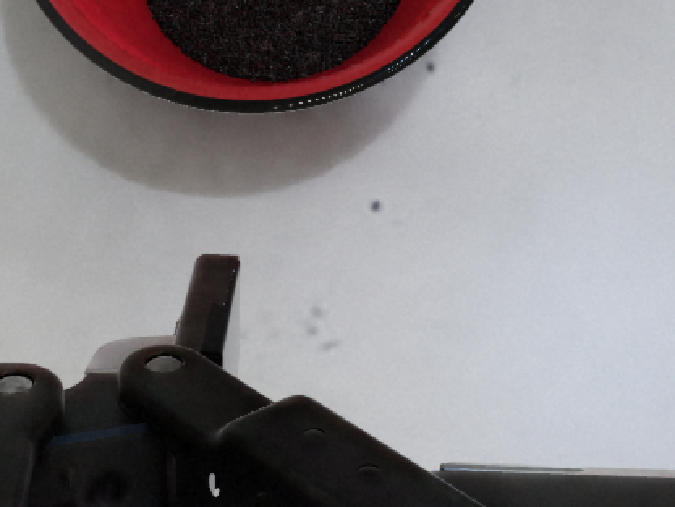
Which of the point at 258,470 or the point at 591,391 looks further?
the point at 591,391

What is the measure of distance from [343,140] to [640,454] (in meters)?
0.14

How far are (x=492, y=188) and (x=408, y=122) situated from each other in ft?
0.12

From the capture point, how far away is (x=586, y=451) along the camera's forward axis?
367mm

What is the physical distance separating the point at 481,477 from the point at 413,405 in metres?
0.24

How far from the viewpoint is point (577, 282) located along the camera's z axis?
0.38 metres

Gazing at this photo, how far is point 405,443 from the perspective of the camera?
0.37 metres

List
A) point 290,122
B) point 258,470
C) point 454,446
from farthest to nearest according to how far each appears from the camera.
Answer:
point 290,122, point 454,446, point 258,470

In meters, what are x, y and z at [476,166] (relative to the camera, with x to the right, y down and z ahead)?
(0.048, -0.030, 0.391)

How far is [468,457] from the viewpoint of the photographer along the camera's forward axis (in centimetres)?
36.7

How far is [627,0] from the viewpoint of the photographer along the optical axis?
1.330ft

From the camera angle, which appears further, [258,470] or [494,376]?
[494,376]

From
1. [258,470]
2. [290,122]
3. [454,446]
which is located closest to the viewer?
[258,470]

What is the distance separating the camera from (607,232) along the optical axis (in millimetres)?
385

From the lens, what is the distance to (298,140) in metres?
0.39

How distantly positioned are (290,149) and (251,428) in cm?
27.2

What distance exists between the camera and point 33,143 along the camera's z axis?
15.57 inches

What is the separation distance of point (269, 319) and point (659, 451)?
5.30 inches

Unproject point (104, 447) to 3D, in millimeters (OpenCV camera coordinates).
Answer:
(-29, 25, 143)

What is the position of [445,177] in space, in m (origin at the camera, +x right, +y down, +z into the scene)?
(0.037, -0.026, 0.390)

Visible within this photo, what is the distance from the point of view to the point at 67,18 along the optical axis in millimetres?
342

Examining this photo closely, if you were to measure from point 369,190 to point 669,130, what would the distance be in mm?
106
